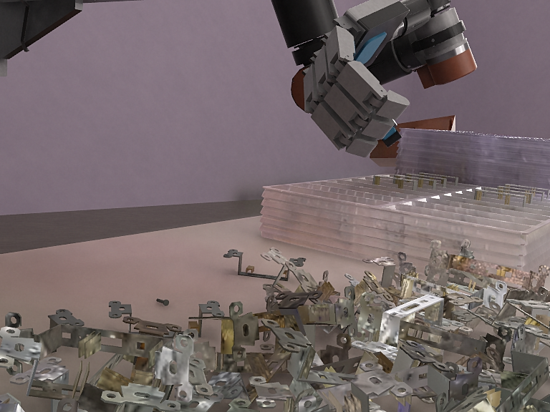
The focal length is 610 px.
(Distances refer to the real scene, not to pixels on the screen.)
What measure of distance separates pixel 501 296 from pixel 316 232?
294mm

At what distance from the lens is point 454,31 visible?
93.1 cm

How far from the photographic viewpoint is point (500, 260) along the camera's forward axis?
62.0 cm

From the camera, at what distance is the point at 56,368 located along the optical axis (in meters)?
0.323

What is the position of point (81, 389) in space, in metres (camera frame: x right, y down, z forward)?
(-0.095, 0.090, 0.301)

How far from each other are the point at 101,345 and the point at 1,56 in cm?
74.9

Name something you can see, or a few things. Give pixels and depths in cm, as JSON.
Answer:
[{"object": "metal bracket", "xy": [231, 253], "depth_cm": 60.9}]

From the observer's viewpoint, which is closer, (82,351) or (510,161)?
(82,351)

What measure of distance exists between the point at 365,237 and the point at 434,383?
38.4 centimetres

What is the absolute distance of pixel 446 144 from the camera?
3.605 feet

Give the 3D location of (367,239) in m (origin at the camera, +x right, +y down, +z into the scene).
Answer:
(0.107, 0.038, 0.708)

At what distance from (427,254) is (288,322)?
12.78 inches

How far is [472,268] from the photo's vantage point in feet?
1.730

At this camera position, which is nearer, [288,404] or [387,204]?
[288,404]

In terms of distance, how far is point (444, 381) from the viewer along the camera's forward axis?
1.053ft

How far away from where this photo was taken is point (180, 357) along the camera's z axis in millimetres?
296

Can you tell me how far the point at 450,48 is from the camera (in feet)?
3.079

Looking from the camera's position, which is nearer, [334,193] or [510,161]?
[334,193]
